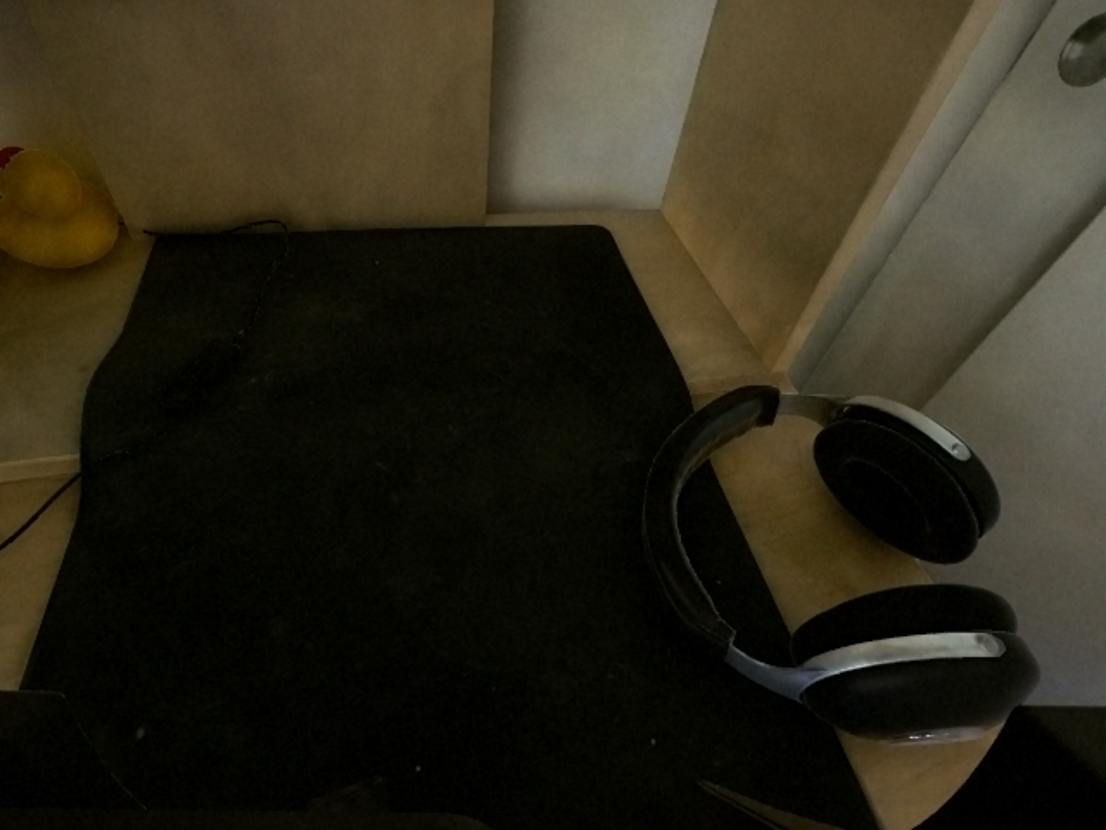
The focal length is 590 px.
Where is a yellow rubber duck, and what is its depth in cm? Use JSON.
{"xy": [59, 222], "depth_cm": 43.8}
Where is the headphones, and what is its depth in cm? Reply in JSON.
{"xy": [892, 472], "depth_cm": 33.8}
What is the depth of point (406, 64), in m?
0.446
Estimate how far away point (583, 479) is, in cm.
40.2
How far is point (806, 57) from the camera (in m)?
0.400
